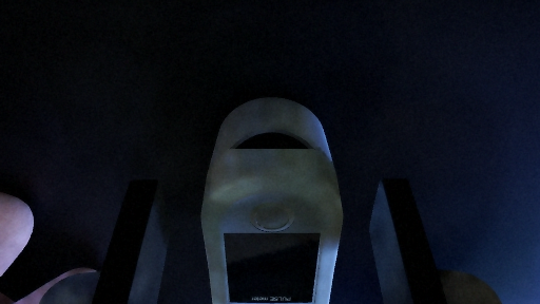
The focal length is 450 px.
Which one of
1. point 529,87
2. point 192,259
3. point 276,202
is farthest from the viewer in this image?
point 192,259

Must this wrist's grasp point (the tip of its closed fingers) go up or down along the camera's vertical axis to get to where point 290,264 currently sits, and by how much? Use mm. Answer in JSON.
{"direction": "down", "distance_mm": 19}

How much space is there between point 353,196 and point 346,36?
0.196ft

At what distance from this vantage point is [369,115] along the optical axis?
0.427ft

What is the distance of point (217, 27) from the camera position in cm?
11.3

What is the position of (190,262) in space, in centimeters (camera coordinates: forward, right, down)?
(17.6, -3.2, 4.4)

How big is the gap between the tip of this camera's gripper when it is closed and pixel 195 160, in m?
0.031

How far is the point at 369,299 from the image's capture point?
0.193 metres

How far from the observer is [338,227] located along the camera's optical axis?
0.362ft

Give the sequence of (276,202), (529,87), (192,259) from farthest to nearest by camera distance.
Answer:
1. (192,259)
2. (529,87)
3. (276,202)

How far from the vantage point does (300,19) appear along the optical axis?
0.111 meters

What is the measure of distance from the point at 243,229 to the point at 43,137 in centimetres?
7.2

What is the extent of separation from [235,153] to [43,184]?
7.9 centimetres

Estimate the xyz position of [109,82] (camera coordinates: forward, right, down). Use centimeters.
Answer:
(12.3, -4.4, -1.9)

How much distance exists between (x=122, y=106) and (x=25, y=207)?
5.5 centimetres

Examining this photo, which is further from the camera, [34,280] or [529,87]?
[34,280]

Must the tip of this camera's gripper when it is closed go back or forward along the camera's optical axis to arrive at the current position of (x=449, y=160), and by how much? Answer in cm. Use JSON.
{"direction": "forward", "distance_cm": 1.8}

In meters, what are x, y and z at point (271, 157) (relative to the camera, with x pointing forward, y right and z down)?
(0.104, 0.000, 0.001)

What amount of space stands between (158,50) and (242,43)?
0.022 m

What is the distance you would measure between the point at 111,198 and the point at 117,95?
0.044 meters

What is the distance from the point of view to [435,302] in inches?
3.42

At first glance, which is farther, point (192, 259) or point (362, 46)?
point (192, 259)

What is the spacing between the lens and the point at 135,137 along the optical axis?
0.136m

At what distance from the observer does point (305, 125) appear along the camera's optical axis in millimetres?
118

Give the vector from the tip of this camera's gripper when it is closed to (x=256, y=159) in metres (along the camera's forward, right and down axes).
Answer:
(-0.020, -0.003, -0.009)

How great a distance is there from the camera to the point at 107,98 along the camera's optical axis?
126 mm

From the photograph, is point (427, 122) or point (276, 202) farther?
point (427, 122)
